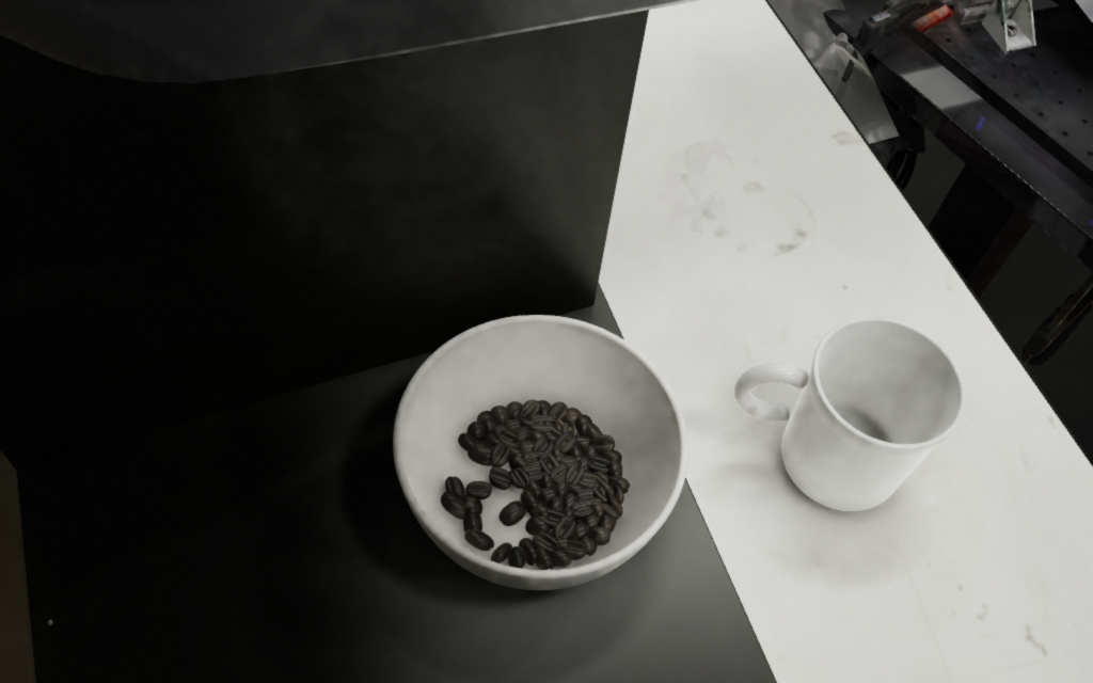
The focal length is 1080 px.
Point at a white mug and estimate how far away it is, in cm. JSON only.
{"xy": [842, 433], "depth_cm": 49.5}
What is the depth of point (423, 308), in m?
0.466
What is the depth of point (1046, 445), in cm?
58.6
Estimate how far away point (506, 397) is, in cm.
47.8
